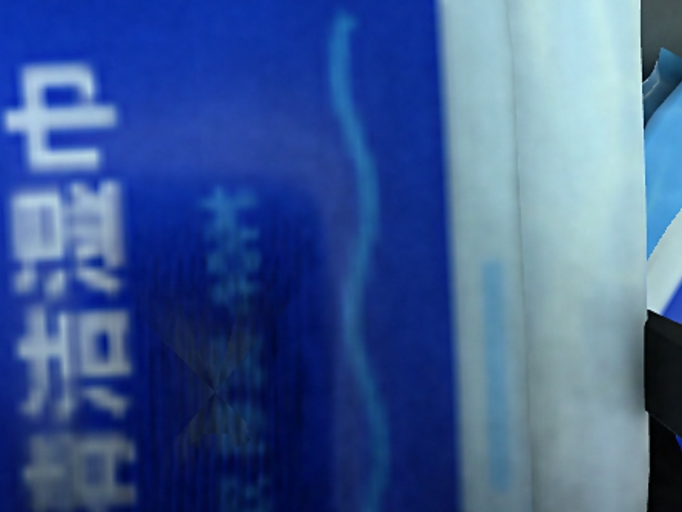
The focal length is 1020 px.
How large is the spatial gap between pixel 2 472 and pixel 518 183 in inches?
2.33

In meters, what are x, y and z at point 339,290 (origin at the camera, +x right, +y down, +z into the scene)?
(0.000, 0.003, 0.100)

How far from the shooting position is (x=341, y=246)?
0.100 meters

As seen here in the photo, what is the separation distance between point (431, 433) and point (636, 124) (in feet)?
0.137

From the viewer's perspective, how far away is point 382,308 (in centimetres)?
10.1

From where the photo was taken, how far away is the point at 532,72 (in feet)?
0.351

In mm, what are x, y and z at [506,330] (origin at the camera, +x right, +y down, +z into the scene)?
(16, 7, 103)

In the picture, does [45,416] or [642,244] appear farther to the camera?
[642,244]

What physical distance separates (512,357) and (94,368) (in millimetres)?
42

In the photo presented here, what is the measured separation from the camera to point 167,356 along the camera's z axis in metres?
0.098

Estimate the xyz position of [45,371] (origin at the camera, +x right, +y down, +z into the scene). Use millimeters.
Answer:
(-29, 11, 97)

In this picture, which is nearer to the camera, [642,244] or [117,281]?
[117,281]

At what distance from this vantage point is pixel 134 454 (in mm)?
97

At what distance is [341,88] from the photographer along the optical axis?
100 mm

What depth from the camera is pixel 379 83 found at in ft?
0.329

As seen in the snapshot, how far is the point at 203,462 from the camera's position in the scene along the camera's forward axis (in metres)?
0.098

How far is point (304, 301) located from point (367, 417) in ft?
0.043

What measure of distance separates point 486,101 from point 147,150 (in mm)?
34

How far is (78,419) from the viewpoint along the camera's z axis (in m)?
0.097

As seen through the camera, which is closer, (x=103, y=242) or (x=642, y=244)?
(x=103, y=242)
